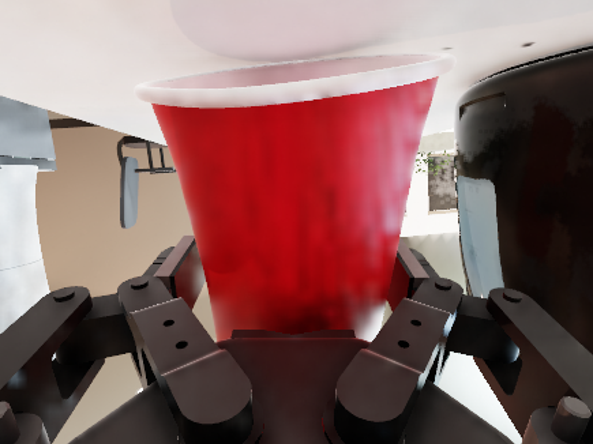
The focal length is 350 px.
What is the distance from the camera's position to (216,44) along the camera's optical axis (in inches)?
5.16

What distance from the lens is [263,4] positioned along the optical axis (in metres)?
0.103

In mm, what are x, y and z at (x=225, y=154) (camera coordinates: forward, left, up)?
(81, 16, 15)

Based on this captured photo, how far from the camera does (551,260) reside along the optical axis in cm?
17.6

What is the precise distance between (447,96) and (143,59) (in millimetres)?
210

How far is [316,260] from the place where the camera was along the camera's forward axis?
3.56 inches

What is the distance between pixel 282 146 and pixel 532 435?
7.9cm

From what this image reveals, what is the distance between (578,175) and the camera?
0.531ft

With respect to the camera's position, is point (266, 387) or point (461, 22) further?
point (461, 22)

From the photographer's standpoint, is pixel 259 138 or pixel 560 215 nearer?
pixel 259 138

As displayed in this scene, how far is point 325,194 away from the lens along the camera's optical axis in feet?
0.274

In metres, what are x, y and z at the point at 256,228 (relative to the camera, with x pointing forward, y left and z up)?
(0.087, 0.010, -0.002)

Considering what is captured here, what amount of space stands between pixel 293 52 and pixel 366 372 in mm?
127

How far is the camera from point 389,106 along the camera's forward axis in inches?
3.09

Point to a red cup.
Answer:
[312,151]

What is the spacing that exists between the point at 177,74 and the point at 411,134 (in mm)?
121

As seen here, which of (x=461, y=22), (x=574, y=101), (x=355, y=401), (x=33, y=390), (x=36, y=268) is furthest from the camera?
(x=36, y=268)

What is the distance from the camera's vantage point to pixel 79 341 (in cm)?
10.0
